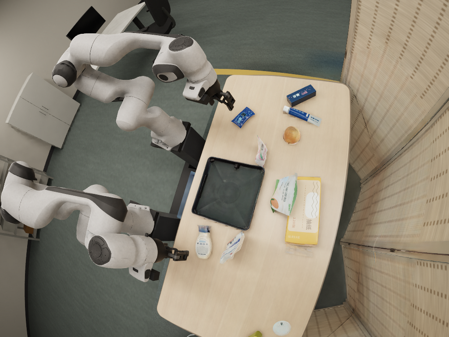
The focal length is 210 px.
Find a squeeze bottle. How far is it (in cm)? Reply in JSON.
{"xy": [201, 242], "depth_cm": 85.2}
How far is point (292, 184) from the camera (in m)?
0.718
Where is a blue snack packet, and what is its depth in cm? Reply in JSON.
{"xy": [244, 117], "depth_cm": 99.2}
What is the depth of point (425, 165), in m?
0.473
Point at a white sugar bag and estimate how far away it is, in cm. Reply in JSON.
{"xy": [234, 247], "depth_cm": 71.5}
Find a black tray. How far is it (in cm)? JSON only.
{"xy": [227, 194], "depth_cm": 92.1}
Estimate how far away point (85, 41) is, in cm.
46.8
